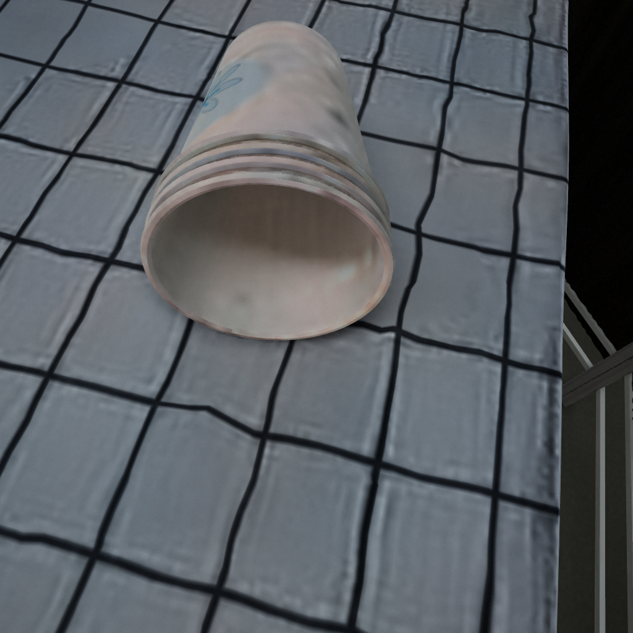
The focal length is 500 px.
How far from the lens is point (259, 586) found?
5.64 inches

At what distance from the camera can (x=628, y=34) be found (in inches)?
23.73

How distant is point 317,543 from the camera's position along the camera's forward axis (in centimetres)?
14.9

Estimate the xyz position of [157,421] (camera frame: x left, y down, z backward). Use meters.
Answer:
(0.052, 0.035, -0.163)

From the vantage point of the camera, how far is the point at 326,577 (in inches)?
5.71

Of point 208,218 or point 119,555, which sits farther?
point 208,218

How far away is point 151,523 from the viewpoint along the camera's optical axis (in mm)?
149

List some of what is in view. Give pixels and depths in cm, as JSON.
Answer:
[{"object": "paper cup", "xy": [217, 245], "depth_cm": 17.9}, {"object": "white paper cups", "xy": [245, 99], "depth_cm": 14.2}]

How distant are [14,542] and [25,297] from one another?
83 millimetres

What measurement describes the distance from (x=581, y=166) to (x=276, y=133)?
747 millimetres

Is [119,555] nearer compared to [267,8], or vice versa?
[119,555]

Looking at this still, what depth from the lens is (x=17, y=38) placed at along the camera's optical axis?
243 millimetres

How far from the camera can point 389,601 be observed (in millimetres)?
143

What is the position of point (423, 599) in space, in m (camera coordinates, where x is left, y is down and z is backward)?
(-0.031, 0.082, -0.143)

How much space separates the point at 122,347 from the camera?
6.84 inches

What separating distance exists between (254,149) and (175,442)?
0.095 metres

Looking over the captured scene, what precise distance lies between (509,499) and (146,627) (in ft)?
0.371

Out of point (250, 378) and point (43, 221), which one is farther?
point (43, 221)
